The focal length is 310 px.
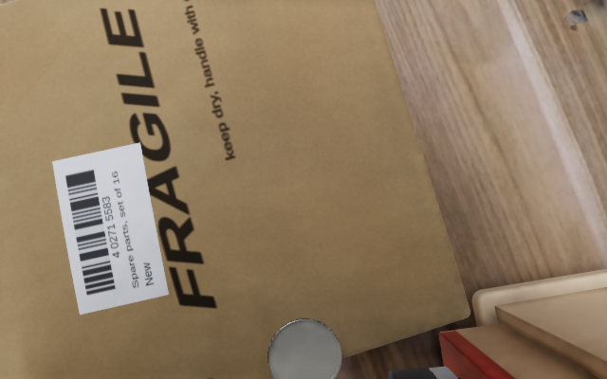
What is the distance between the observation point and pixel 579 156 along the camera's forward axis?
0.19 metres

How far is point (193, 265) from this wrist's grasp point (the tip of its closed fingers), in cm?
5.0

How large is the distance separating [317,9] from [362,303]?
10.1cm

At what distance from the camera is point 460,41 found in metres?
0.20

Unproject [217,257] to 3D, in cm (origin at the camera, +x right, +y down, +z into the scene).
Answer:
(-2.8, 2.2, 10.1)

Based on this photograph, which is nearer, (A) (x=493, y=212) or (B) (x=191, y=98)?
(B) (x=191, y=98)

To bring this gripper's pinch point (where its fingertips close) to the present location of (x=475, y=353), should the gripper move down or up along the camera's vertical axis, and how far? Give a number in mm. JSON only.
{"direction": "down", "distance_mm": 22}

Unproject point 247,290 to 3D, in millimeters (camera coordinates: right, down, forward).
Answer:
(-18, 33, 101)

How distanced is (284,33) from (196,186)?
6.0 cm

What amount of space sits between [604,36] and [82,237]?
304mm

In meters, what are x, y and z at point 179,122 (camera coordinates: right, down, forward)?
(-0.041, -0.022, 0.103)

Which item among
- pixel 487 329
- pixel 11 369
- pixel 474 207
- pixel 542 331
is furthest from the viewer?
pixel 474 207

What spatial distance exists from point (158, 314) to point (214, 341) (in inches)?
0.79

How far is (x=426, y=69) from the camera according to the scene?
19.7 cm

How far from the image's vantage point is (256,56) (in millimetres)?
105

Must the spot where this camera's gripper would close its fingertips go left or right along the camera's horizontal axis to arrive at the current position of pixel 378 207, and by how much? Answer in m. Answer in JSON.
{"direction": "right", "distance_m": 0.025}

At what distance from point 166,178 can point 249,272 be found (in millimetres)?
41

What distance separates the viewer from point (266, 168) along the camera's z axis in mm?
103

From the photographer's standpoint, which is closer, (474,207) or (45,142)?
(45,142)

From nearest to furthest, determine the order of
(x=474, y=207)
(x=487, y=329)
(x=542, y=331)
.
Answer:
(x=542, y=331), (x=487, y=329), (x=474, y=207)

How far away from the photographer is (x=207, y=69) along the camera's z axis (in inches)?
4.12

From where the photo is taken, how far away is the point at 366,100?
0.10 meters

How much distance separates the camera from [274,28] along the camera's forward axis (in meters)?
0.11

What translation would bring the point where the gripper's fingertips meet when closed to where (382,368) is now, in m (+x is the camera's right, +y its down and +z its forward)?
(0.047, 0.051, 0.102)

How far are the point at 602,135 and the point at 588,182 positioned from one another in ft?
0.10

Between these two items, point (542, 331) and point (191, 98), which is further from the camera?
point (542, 331)

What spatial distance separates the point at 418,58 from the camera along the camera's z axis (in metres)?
0.20
